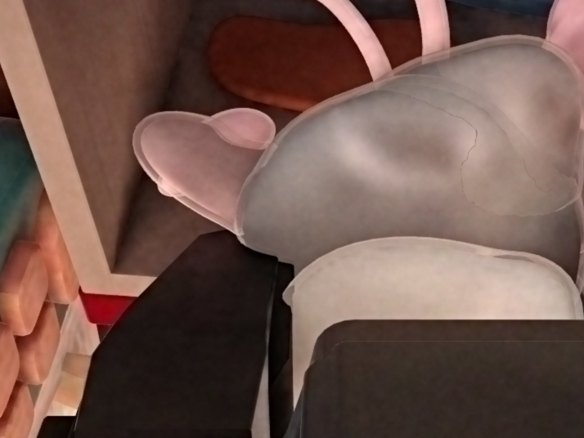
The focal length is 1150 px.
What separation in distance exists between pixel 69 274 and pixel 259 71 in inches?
3.94

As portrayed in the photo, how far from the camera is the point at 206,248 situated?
122 millimetres

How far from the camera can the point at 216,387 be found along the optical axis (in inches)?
3.67

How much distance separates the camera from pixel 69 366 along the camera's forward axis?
30.5 centimetres

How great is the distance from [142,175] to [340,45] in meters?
0.044

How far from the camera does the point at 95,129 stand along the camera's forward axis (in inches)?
6.72

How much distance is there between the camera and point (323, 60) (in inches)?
8.14

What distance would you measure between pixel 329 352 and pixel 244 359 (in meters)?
0.035

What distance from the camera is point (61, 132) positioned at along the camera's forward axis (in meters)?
0.159

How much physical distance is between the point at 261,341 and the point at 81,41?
7.7 cm

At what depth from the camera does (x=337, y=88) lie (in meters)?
0.202

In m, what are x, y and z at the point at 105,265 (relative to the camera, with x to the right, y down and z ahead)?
(-0.029, 0.007, 0.181)

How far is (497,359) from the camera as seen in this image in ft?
0.200

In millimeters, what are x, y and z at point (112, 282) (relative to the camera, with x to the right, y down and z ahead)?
(-28, 10, 184)
